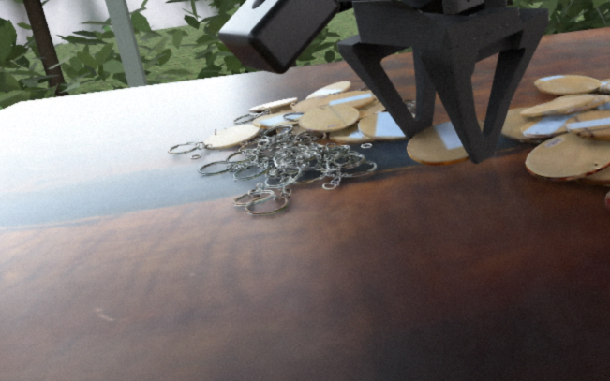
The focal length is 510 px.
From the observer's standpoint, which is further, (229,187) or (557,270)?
(229,187)

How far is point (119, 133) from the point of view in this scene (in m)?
0.52

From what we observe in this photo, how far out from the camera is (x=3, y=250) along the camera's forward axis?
11.86 inches

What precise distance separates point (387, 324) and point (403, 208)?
99 mm

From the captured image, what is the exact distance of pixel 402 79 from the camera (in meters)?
0.58

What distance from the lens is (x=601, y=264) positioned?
0.21 m

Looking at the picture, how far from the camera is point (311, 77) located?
2.193 feet

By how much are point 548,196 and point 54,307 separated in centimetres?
25.1

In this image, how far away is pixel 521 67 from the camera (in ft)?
0.83

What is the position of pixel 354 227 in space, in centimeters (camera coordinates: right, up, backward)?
(2.6, -2.0, -26.6)

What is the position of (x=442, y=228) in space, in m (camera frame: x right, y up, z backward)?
(0.069, -0.019, -0.252)

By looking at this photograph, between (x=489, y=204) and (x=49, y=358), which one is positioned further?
(x=489, y=204)

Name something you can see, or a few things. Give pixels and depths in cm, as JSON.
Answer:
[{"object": "silver key ring", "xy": [260, 192], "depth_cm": 32.3}, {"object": "key tag", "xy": [229, 135], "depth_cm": 44.4}, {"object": "tan round tag", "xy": [588, 161], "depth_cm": 27.7}]

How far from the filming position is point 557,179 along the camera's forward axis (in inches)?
10.96

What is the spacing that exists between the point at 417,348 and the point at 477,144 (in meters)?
0.13

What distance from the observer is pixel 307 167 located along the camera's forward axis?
1.133 feet

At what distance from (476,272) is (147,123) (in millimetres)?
427

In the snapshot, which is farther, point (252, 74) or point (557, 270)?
point (252, 74)
